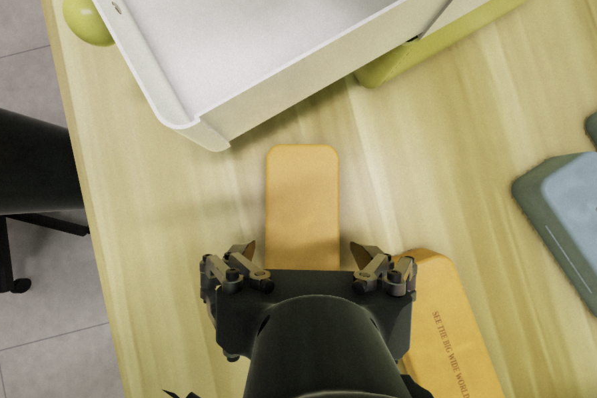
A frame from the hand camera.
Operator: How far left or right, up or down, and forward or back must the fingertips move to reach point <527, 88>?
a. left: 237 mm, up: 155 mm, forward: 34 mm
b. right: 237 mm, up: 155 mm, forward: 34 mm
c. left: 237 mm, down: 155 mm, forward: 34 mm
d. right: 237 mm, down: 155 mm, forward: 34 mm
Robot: b
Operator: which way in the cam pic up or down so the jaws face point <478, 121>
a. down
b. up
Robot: b
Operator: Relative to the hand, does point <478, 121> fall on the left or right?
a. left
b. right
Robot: b
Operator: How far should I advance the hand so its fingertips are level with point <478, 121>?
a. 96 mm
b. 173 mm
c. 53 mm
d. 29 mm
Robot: d
